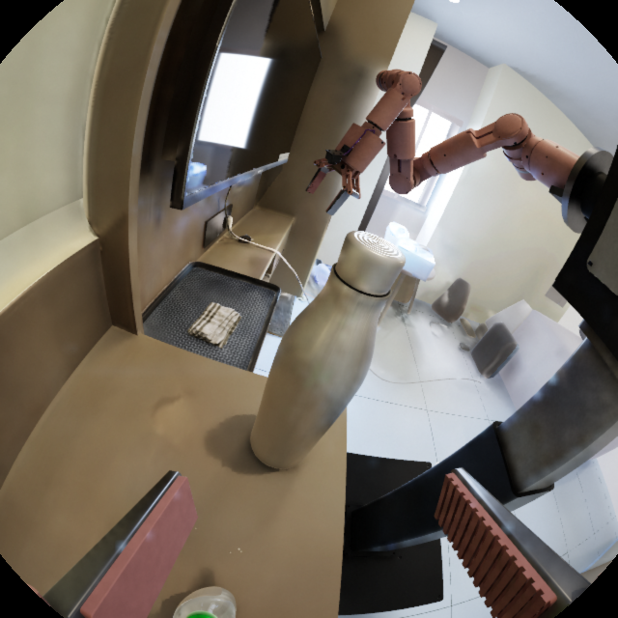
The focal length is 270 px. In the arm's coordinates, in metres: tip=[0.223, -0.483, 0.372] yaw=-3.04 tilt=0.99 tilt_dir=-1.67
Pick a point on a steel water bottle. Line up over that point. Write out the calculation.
Steel water bottle: pixel (301, 407)
Spot straight below the gripper: (243, 536)
Offset right in the picture: about 0.024 m
Offset up in the picture: about 0.105 m
Picture right, in the arm's axes = (cos(yaw), sin(yaw)) = (cos(-3.04), sin(-3.04)) = (-0.995, -0.101)
Picture up, in the arm's axes = (-sin(yaw), cos(yaw)) = (0.101, -0.995)
Move = offset right * picture right + offset up * picture up = 0.024 * (-0.995, -0.101) + 0.105 * (0.101, -0.995) = (-0.013, -0.107) m
Target = tip + move = (0.223, -0.483) + (-0.013, -0.107) = (0.210, -0.590) m
Length of the move = sqrt((-0.013)^2 + (-0.107)^2) = 0.108 m
Lined up already (within 0.02 m)? 0.108 >= 0.02, so no
